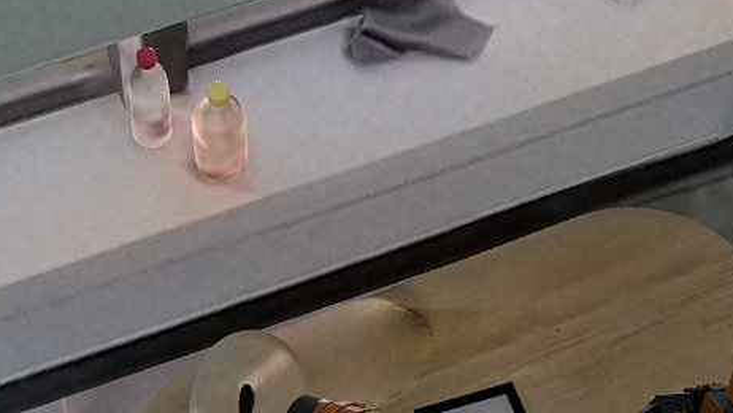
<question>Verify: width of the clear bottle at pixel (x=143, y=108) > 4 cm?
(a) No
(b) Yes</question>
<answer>(b) Yes</answer>
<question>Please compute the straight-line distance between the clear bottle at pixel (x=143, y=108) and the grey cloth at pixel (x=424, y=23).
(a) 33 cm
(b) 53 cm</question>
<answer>(b) 53 cm</answer>
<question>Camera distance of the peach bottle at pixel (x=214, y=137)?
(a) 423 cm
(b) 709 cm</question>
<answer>(a) 423 cm</answer>
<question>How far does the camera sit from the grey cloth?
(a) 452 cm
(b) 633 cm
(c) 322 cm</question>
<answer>(a) 452 cm</answer>
